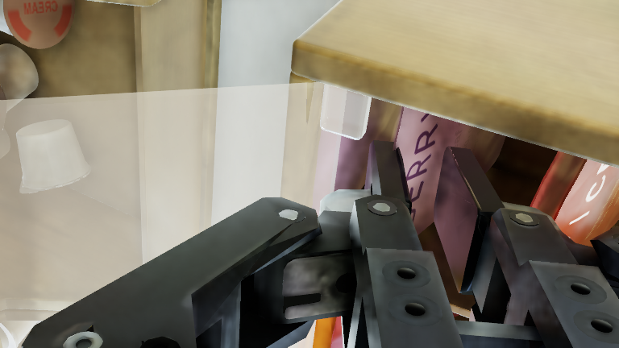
camera to the spot at (513, 346) distance pls
Answer in a sentence. The camera is 0.105 metres from the spot at (513, 346).
Checking: how far is the spot at (381, 97) from my camera right now? Tell me briefly. 0.141 metres from the camera.
Give me the depth of the spot at (498, 145). Tell me briefly. Looks like 0.229 metres.
How much distance lies between the spot at (513, 346) and the spot at (381, 97), point to point? Answer in a sentence. I get 0.060 metres.
For my depth test, please say which of the spot at (459, 306) and the spot at (604, 41) is the farther object. Answer in a sentence. The spot at (459, 306), it's more distant.
Would you say the spot at (607, 226) sits under 0.4 metres away from the camera? yes
